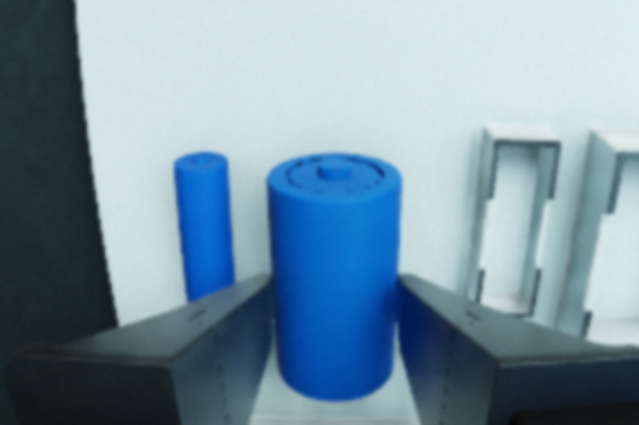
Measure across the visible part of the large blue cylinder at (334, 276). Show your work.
True span ≈ 6.4 cm
Edge pixels: (334, 152), (334, 402)
Span in the image = 402 − 152 = 250 px
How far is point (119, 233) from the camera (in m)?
0.179
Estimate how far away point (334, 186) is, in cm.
14.4
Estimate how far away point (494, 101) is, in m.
0.163
